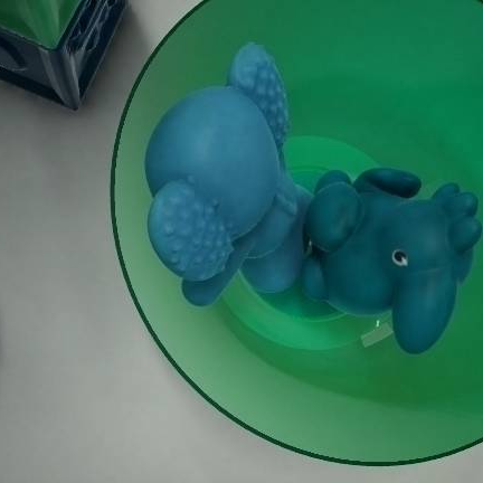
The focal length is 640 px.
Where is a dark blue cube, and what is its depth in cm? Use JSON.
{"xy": [37, 74], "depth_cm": 23.4}
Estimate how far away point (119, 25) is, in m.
0.264
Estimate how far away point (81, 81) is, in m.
0.248
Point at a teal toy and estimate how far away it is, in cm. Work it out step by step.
Location: (365, 273)
Edges: (304, 219), (465, 280)
Span in the image = sqrt((465 - 304)^2 + (280 - 219)^2) = 172 px
Actual span: about 5.9 cm
Depth = focal length * actual span / span in the image = 640 * 5.9 / 172 = 22.0 cm
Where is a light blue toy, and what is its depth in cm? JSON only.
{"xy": [216, 181], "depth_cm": 17.6}
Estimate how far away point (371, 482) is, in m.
0.254
